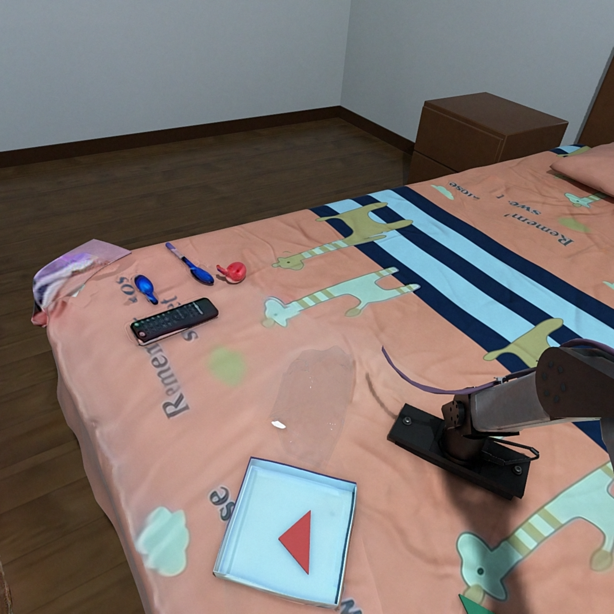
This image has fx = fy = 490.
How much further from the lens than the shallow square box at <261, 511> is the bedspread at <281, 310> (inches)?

13.6 inches

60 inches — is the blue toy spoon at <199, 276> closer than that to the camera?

Yep

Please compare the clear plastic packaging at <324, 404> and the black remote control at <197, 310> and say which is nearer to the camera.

The clear plastic packaging

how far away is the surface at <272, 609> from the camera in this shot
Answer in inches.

23.9 inches

